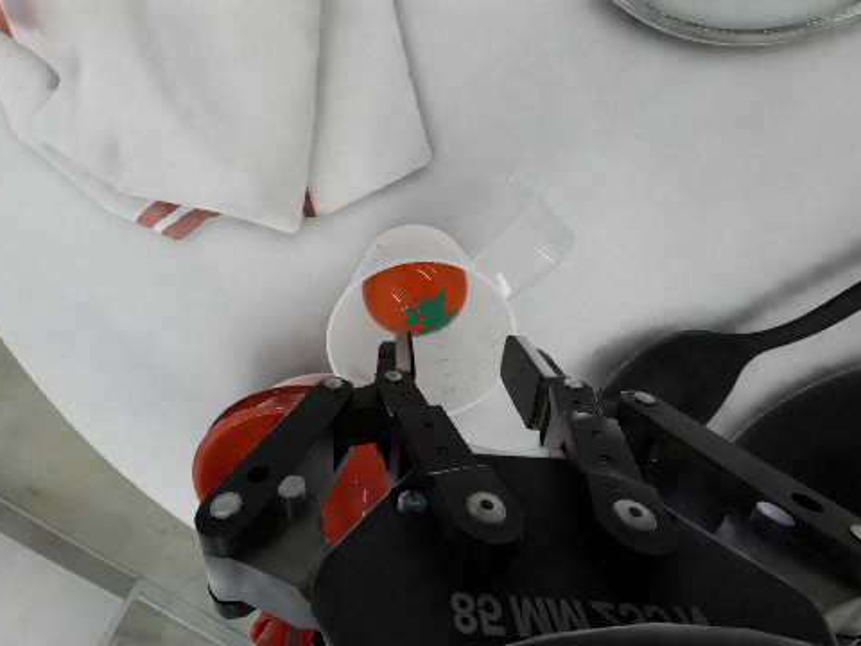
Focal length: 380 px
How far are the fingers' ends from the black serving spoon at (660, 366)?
about 18.3 centimetres
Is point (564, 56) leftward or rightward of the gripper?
right
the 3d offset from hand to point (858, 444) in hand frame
right by 23.3 centimetres; down by 6.8 centimetres; forward by 2.8 centimetres
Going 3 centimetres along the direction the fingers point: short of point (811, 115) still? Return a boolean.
true
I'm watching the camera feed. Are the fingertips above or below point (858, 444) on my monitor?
above
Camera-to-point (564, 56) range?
about 18.6 centimetres
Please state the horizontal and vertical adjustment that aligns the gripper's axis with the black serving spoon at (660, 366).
right by 15.5 centimetres; down by 5.1 centimetres
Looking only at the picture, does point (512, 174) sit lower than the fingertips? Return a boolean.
false
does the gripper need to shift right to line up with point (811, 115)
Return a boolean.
true
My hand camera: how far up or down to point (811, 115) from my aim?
up by 9.8 centimetres
